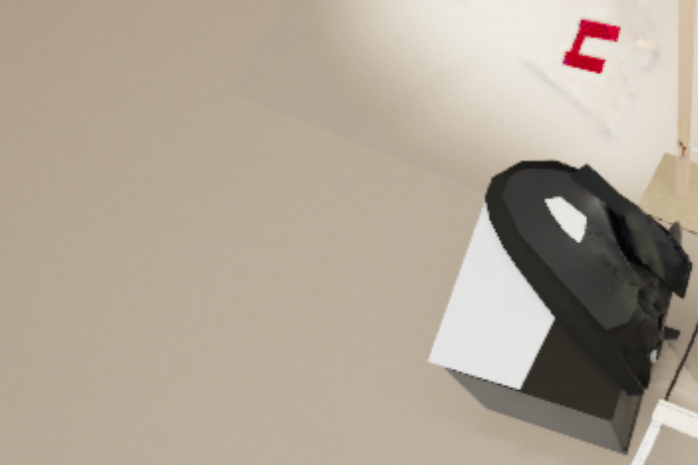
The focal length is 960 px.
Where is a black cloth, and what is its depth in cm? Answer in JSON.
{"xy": [621, 320], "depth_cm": 193.2}
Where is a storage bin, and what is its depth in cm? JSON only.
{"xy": [510, 326], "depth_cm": 206.2}
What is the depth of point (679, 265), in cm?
193.6
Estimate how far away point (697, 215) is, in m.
2.511
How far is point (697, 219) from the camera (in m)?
2.508
